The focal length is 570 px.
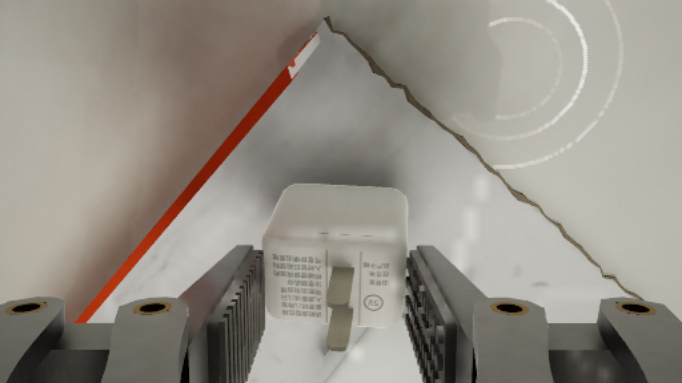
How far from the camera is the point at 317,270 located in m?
0.148

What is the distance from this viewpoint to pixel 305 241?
0.147 metres

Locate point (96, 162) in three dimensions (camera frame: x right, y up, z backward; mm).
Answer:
(-86, 10, -201)

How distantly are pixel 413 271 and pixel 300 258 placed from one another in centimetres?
3.0

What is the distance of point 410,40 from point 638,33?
64 millimetres

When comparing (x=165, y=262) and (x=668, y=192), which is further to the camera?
(x=165, y=262)

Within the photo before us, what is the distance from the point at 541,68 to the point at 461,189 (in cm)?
4.5

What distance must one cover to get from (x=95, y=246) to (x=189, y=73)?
8.1cm

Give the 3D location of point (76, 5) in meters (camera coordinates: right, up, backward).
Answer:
(-0.082, 0.058, -0.178)

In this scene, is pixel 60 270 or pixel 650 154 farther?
pixel 60 270

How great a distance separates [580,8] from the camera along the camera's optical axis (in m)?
0.162

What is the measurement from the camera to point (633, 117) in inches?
6.81

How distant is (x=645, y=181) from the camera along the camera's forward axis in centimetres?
18.1

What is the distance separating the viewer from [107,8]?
0.177 m

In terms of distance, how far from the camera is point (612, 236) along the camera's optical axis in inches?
7.49

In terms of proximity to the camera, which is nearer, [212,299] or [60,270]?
[212,299]

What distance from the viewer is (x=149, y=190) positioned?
7.99 inches
